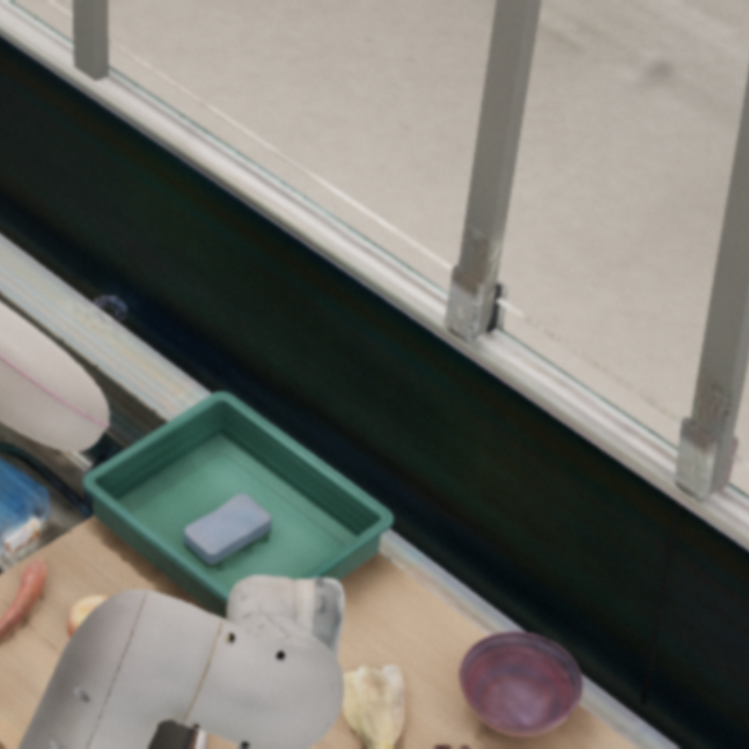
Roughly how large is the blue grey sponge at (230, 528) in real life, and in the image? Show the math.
Real span ≈ 11.5 cm
Opposite edges: (191, 553), (262, 509)
Span in pixels = √((262 - 191)² + (553 - 509)²) = 84 px
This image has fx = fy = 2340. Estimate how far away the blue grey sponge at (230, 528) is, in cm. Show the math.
Depth = focal length × real span / span in pixels = 2340 × 11.5 / 84 = 320.4 cm
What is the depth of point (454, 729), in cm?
293.8
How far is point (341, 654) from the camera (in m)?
3.020
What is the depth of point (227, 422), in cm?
327.3
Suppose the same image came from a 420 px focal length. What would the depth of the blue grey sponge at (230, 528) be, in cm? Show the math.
Depth = focal length × real span / span in pixels = 420 × 11.5 / 84 = 57.5 cm
